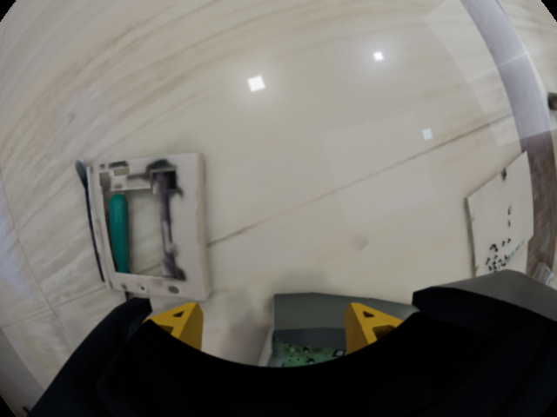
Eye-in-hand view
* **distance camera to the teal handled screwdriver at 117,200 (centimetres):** 18.6
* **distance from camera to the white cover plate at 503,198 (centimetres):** 20.3
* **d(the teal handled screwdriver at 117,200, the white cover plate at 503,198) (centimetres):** 45.5
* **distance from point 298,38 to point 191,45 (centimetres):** 10.6
